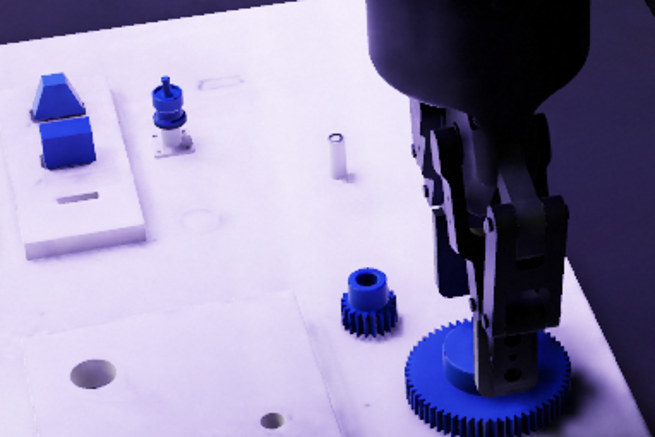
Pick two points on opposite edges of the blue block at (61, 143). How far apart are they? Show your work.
Actual size ≈ 2.1 cm
Opposite edges: (41, 147), (92, 138)
Size in the image = √((92 - 41)² + (147 - 138)²) = 52 px
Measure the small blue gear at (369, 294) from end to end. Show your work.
Actual size ≈ 2.6 cm
Opposite edges: (369, 267), (369, 333)
Size in the image = 333 - 267 = 66 px
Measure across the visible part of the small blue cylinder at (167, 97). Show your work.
Actual size ≈ 2.4 cm
Opposite edges: (166, 75), (170, 129)
Size in the image = √((170 - 166)² + (129 - 75)²) = 54 px
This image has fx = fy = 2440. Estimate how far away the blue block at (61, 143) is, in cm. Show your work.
Depth = focal length × actual size / size in the image = 2440 × 2.1 / 52 = 98.5 cm
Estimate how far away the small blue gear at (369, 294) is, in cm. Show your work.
Depth = focal length × actual size / size in the image = 2440 × 2.6 / 66 = 96.1 cm
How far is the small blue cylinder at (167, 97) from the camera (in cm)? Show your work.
Depth = focal length × actual size / size in the image = 2440 × 2.4 / 54 = 108.4 cm
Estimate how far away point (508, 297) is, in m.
0.831
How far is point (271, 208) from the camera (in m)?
1.009
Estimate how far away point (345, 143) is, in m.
1.046
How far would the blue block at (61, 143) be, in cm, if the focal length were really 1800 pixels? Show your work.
Depth = focal length × actual size / size in the image = 1800 × 2.1 / 52 = 72.7 cm
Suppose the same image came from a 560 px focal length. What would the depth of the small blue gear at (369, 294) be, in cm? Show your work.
Depth = focal length × actual size / size in the image = 560 × 2.6 / 66 = 22.1 cm
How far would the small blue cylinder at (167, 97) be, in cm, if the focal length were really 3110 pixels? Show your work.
Depth = focal length × actual size / size in the image = 3110 × 2.4 / 54 = 138.2 cm
